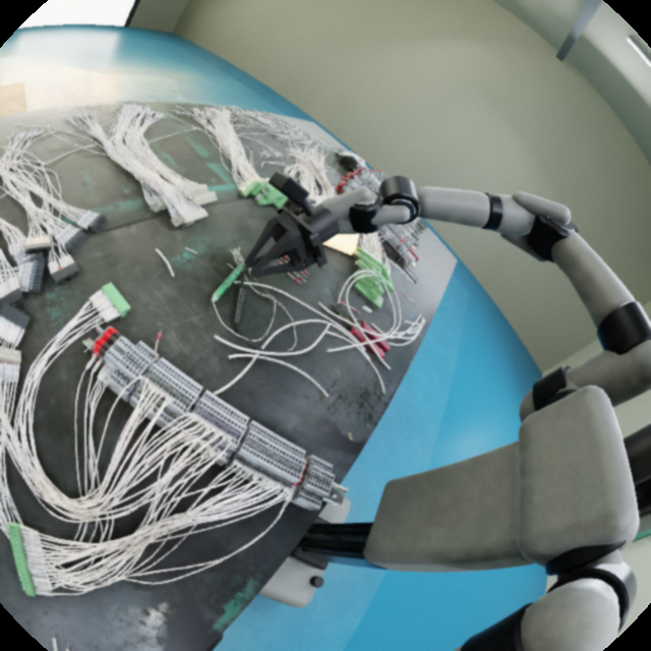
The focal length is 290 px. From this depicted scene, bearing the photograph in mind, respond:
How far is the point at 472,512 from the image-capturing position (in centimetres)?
29.4

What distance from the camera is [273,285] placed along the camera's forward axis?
1.895 feet

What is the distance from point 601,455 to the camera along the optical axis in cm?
17.7

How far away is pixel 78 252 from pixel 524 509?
27.55 inches

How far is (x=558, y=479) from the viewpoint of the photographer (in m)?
0.205

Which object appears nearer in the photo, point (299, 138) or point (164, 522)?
point (164, 522)

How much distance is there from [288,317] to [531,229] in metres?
0.475

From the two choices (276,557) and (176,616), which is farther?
(276,557)

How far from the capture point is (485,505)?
0.940ft

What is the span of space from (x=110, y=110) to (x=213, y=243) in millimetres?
667

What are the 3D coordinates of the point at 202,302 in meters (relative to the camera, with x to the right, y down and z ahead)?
(-0.203, -0.038, 0.459)

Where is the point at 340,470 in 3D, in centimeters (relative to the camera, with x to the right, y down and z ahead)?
(2.4, 23.6, 44.0)

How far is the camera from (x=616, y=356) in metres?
0.247

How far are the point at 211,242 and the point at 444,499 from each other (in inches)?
23.84

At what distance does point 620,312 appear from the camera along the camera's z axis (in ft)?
0.818

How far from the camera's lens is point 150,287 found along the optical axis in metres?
0.411

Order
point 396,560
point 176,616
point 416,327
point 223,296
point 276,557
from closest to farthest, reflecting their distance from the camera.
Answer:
point 176,616
point 276,557
point 396,560
point 223,296
point 416,327
